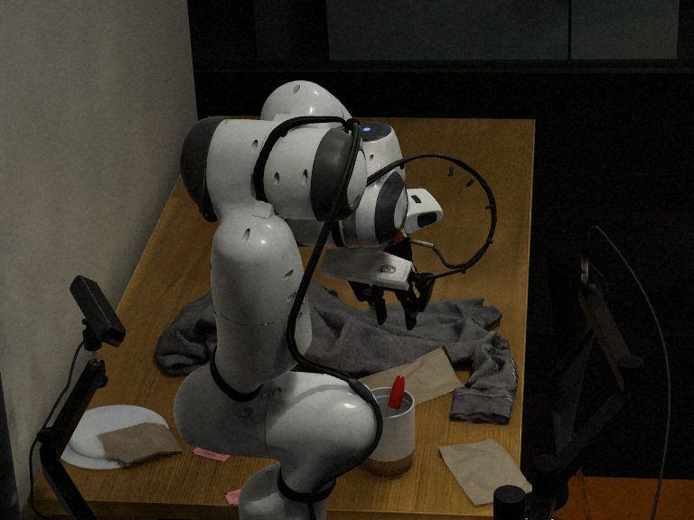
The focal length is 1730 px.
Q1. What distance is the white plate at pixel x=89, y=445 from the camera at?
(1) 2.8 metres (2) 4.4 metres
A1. (1) 2.8 metres

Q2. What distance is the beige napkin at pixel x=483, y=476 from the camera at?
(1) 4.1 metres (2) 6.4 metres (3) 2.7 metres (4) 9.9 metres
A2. (3) 2.7 metres

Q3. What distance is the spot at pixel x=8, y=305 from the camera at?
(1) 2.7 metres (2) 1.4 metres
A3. (1) 2.7 metres

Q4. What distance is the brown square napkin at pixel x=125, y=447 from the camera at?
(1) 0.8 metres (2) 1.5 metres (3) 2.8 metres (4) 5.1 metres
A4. (3) 2.8 metres

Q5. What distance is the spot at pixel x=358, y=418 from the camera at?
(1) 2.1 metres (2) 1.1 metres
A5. (1) 2.1 metres

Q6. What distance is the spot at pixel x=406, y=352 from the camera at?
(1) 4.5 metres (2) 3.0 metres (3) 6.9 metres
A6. (2) 3.0 metres

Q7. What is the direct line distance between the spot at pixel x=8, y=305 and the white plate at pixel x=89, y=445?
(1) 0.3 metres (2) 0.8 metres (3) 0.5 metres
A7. (1) 0.3 metres

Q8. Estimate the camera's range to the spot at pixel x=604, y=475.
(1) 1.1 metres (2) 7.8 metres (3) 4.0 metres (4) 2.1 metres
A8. (3) 4.0 metres

